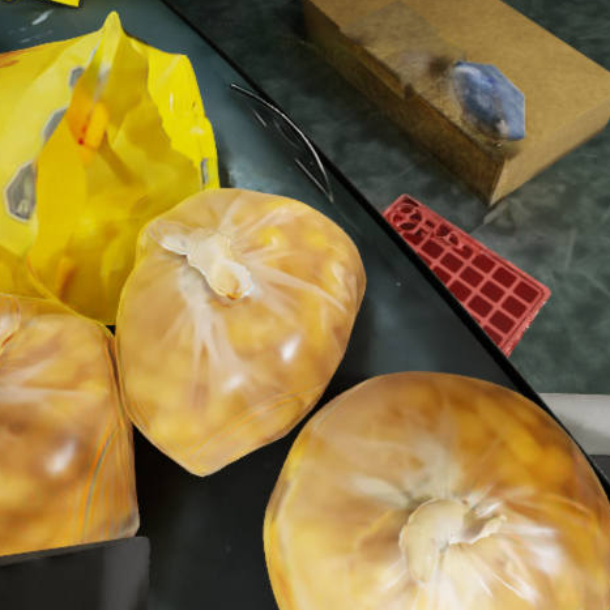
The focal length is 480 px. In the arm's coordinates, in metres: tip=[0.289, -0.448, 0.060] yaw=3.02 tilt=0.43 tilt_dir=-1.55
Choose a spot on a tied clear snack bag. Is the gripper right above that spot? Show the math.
Tied clear snack bag: pixel (208, 354)
Spot straight below the gripper: (403, 553)
Gap right in the picture ~ -0.086 m
Gap up in the picture ~ 0.078 m
Picture right, in the arm's axes = (cos(yaw), sin(yaw)) = (cos(3.02), sin(3.02)) = (-0.993, 0.121)
Picture up, in the arm's axes = (-sin(yaw), cos(yaw)) = (-0.121, -0.993)
Move = gap right * picture right + gap up * picture up = -0.086 * (-0.993, 0.121) + 0.078 * (-0.121, -0.993) = (0.076, -0.088) m
Goal = tip + move = (0.289, -0.448) + (0.076, -0.088) = (0.365, -0.536) m
Distance to move = sqrt(0.076**2 + (-0.088)**2) = 0.116 m
Lined up (within 0.02 m)? 0.116 >= 0.02, so no
